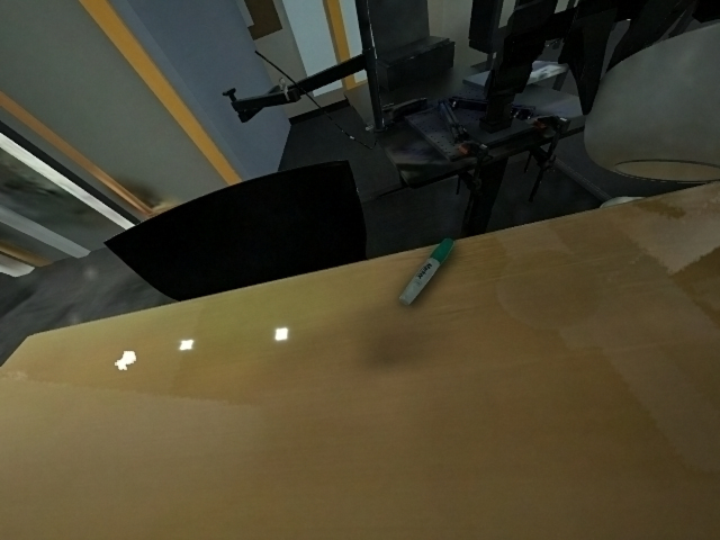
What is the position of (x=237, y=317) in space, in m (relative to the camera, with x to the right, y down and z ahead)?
(-0.220, 0.086, 0.378)

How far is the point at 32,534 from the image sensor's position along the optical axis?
25.8cm

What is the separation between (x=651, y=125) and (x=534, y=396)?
261 millimetres

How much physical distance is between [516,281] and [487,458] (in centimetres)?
21.4

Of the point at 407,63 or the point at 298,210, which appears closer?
the point at 298,210

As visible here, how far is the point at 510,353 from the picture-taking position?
249 millimetres

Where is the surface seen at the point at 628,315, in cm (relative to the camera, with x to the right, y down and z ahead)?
(31.1, 5.3, 24.3)

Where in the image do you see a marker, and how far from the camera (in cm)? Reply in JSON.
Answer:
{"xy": [429, 271], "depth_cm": 31.7}

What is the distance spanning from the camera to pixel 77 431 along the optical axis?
0.32 meters

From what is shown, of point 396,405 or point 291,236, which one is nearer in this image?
point 396,405

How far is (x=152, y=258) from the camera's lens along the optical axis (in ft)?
1.38

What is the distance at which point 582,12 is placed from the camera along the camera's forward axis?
0.647 feet

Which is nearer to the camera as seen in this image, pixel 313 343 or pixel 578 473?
pixel 578 473

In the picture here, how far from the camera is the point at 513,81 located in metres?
0.50

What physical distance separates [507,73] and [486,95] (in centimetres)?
6.3

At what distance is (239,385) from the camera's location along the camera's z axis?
0.30 meters

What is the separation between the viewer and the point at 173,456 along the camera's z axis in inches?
10.69

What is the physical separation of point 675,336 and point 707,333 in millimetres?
27
